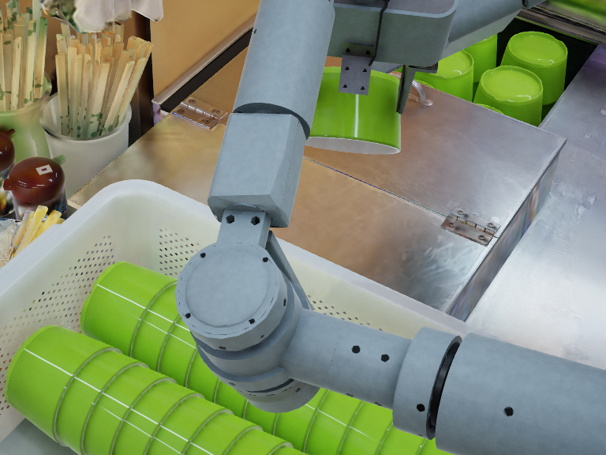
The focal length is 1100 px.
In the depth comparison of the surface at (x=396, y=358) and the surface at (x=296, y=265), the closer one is the surface at (x=396, y=358).
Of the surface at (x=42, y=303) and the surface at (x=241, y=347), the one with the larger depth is the surface at (x=42, y=303).
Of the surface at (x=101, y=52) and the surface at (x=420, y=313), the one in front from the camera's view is the surface at (x=420, y=313).
